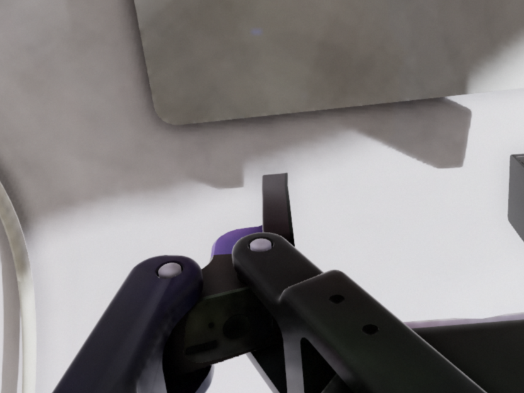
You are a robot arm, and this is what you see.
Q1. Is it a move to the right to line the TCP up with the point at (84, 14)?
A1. no

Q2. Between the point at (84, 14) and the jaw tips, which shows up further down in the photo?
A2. the jaw tips

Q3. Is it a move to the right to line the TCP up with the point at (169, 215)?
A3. no

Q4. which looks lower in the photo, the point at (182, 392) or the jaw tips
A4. the point at (182, 392)

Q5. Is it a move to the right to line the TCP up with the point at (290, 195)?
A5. no

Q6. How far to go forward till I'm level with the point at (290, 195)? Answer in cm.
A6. 1.5 centimetres

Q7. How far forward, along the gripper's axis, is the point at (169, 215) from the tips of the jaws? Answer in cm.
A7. 1.4 centimetres

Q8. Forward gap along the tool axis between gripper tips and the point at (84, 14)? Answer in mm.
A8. 5 millimetres

